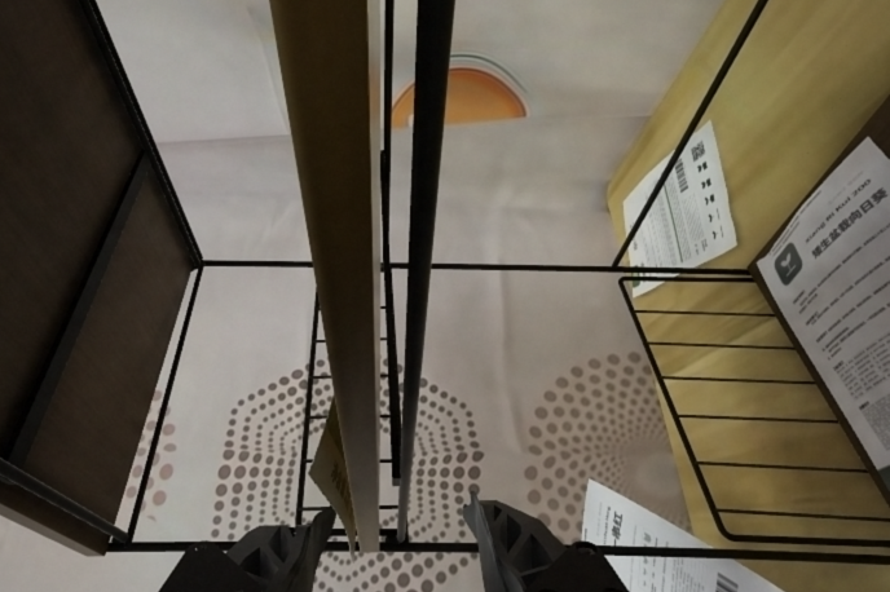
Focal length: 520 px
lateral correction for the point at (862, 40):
Right.
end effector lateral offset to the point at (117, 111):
0.144 meters to the left.
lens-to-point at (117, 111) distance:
0.267 meters.
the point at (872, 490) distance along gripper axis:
0.102 meters.
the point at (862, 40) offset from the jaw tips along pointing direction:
0.106 meters.
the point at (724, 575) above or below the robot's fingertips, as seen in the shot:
Below.
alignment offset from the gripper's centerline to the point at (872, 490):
0.278 meters to the right, 0.044 meters down.
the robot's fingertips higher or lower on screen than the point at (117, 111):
Lower.
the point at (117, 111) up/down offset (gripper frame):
0.168 meters up.
